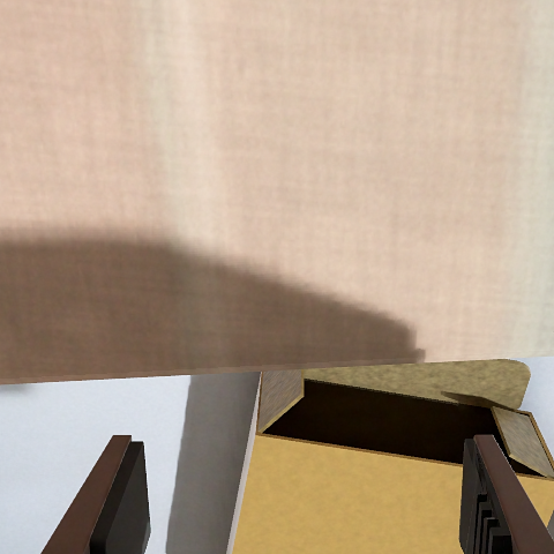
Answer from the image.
1. What is the lateral distance, with direction, from the gripper tips to point (296, 509)?
left 0.003m
2. in my own camera frame should I move up or down so I'm pointing straight at point (296, 509)
down
3. How far forward of the tool tip is point (364, 397), along the tool axis?
0.095m
4. Which side of the fingers is point (455, 513) on, and how far over?
right 0.049m
5. Tell me if point (364, 397) is further right than the fingers. Return a boolean.
true
6. How far must I push the gripper forward so the fingertips line up with point (296, 509)?
0.059m
